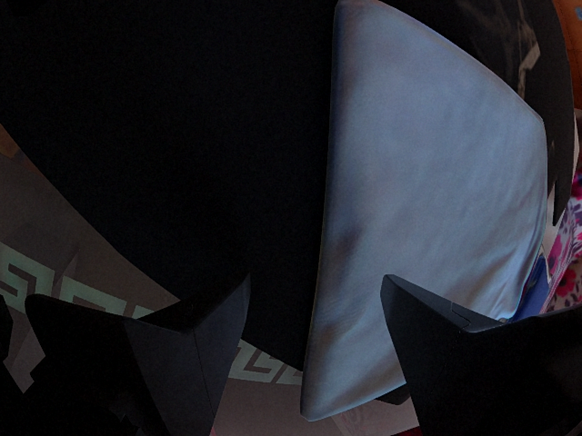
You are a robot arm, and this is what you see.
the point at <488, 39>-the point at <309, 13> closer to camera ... the point at <309, 13>
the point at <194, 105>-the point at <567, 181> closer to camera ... the point at <194, 105>
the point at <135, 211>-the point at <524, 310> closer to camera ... the point at <135, 211>
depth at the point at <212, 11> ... 7.8 cm
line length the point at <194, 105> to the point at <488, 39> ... 21.0 cm
